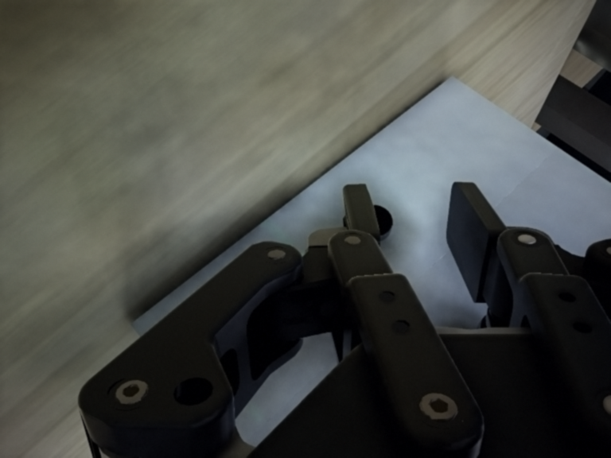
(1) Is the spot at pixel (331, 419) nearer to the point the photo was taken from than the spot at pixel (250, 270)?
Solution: Yes.
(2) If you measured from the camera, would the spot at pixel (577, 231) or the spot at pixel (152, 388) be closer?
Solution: The spot at pixel (152, 388).
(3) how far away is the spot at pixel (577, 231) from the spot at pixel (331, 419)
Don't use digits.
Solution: Fourteen centimetres.
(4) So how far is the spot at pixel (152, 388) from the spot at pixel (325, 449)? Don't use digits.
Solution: Three centimetres.
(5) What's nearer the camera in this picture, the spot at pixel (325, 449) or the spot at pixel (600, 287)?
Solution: The spot at pixel (325, 449).
